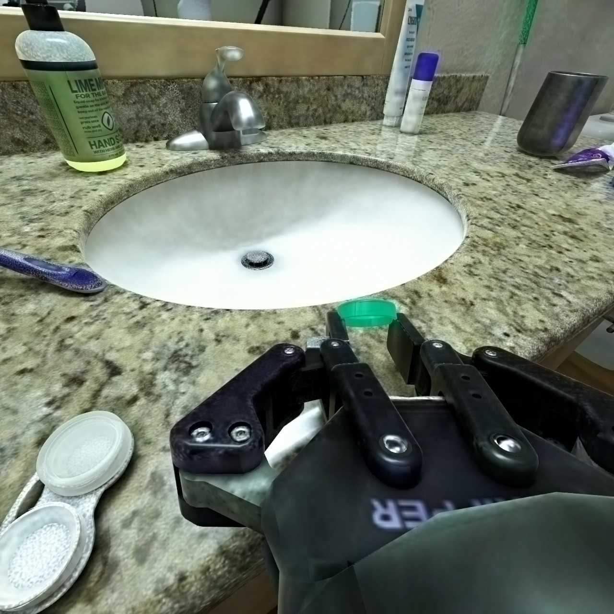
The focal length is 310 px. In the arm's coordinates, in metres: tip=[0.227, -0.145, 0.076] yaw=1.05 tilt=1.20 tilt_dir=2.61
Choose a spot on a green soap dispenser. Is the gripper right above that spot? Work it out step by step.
Green soap dispenser: at (88, 115)
Spot straight below the gripper: (357, 353)
Gap right in the picture ≈ -0.271 m
Gap up in the picture ≈ 0.272 m
Picture right, in the arm's axes = (cos(yaw), sin(yaw)) = (cos(1.05), sin(1.05)) = (0.498, 0.867)
Picture up, in the arm's axes = (-sin(yaw), cos(yaw)) = (-0.867, 0.498)
Move = gap right × picture right + gap up × picture up = -0.271 × (0.498, 0.867) + 0.272 × (-0.867, 0.498) = (-0.371, -0.100) m
Target = tip + move = (0.227, -0.145) + (-0.371, -0.100) = (-0.144, -0.245) m
Length of the move = √((-0.371)² + (-0.100)²) = 0.384 m
Lined up (within 0.02 m)? 0.384 ≥ 0.02, so no
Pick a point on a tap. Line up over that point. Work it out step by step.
Tap: at (216, 130)
Spot straight below the gripper: (357, 353)
Gap right in the picture ≈ -0.161 m
Gap up in the picture ≈ 0.387 m
Picture right, in the arm's axes = (cos(yaw), sin(yaw)) = (cos(1.05), sin(1.05)) = (0.498, 0.867)
Picture up, in the arm's axes = (-sin(yaw), cos(yaw)) = (-0.867, 0.498)
Move = gap right × picture right + gap up × picture up = -0.161 × (0.498, 0.867) + 0.387 × (-0.867, 0.498) = (-0.416, 0.053) m
Target = tip + move = (0.227, -0.145) + (-0.416, 0.053) = (-0.189, -0.092) m
Length of the move = √((-0.416)² + 0.053²) = 0.419 m
Lined up already (within 0.02 m)? 0.419 ≥ 0.02, so no
